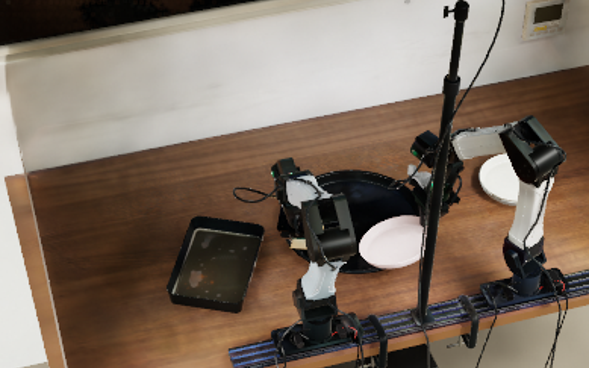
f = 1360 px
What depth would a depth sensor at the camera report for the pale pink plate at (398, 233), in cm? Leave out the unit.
329

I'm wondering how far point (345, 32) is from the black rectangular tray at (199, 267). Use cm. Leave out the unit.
74

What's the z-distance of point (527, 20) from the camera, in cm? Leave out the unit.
365

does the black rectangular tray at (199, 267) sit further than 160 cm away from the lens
Yes

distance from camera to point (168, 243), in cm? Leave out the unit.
332

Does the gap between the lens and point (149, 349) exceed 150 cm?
Yes

